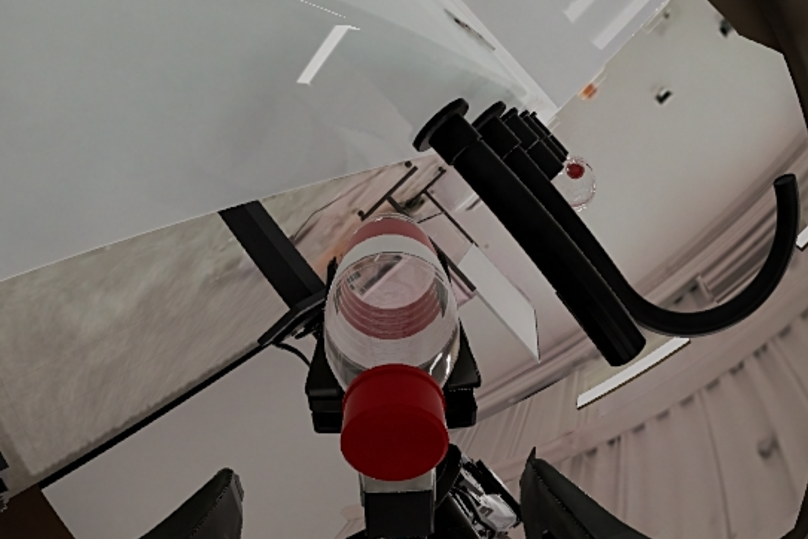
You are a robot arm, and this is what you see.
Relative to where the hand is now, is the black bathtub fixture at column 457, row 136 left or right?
I'd say right.
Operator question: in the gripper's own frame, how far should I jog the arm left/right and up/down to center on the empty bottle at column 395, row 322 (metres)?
You'd move 0.005 m to the right and 0.016 m up.
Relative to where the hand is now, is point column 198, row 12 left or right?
I'd say left.
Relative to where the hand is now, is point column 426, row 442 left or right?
I'd say right.
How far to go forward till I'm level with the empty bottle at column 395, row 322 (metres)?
Around 0.058 m to go.
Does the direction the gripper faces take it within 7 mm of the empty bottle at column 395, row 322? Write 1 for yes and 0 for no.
0
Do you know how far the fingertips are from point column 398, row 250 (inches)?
I estimate 4.5 in.
